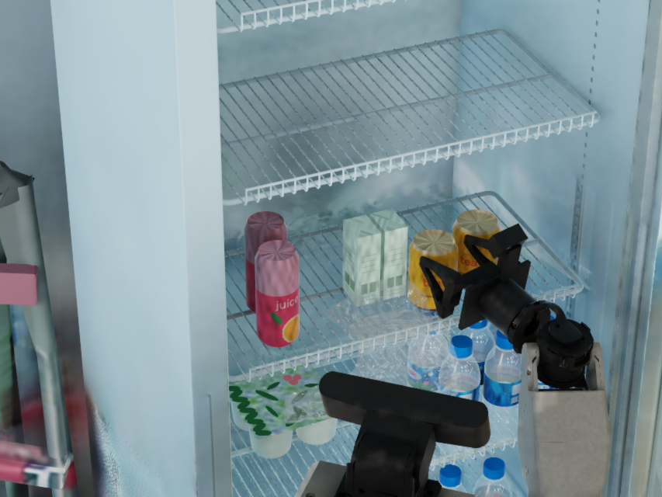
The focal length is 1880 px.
The camera sees pixel x=544, y=412 at a depth of 2.20 m.
The z-distance from the camera to the small milk carton at pixel x=362, y=248 is 2.36 m.
Going straight from the pink drink can at pixel x=279, y=295 to the small milk carton at pixel x=362, y=248 covers 0.14 m.
